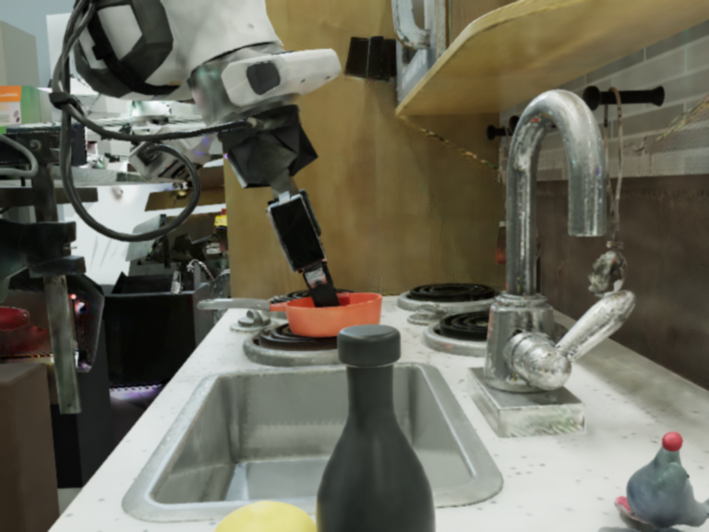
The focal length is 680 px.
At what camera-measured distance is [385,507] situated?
16.7cm

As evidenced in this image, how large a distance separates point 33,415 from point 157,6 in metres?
1.106

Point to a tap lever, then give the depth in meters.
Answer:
[546,372], 0.376 meters

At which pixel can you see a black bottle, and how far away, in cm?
[358,480], 17.0 cm

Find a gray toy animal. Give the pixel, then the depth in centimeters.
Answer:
(655, 494), 26.0 centimeters

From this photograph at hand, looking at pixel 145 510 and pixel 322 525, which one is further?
pixel 145 510

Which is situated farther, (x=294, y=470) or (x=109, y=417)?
(x=109, y=417)

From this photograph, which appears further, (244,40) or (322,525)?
(244,40)

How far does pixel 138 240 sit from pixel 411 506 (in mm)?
313

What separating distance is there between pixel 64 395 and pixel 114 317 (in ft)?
4.446

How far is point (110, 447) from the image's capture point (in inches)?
74.00

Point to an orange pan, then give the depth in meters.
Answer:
(307, 325), 0.577 meters

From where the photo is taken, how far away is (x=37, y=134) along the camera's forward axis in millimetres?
567

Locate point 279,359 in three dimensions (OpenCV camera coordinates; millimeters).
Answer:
(-63, 78, 569)

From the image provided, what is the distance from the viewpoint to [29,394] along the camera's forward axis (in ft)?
4.532

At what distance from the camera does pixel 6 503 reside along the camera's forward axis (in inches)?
52.55

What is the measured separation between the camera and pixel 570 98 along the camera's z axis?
35.1 cm

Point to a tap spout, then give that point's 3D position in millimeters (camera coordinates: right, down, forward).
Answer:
(520, 215), at (101, -31, 415)

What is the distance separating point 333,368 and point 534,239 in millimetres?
205

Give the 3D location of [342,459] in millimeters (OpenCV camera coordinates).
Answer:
(-3, 49, 174)

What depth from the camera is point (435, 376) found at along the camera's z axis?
20.06 inches

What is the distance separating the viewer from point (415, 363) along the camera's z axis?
0.548 m
